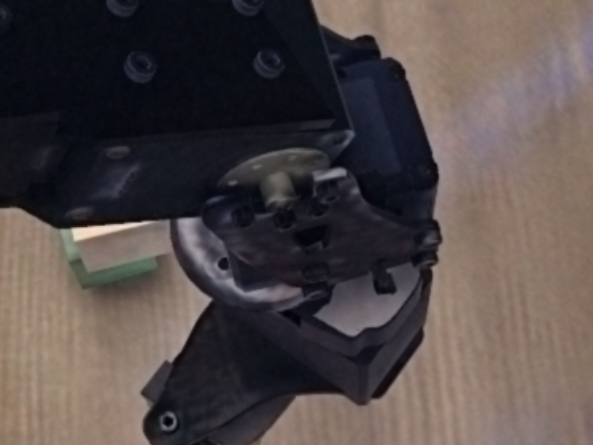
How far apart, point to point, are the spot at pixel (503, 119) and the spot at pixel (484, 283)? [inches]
2.6 inches
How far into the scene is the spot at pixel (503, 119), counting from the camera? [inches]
20.4 inches
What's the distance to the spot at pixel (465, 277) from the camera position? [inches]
19.5 inches
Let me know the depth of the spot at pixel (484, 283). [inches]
19.4 inches
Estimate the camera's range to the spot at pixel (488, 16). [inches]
21.0 inches
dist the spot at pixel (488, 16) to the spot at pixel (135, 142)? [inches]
13.4 inches
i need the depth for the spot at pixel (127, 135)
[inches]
8.4 inches
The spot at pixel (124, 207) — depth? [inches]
9.4 inches
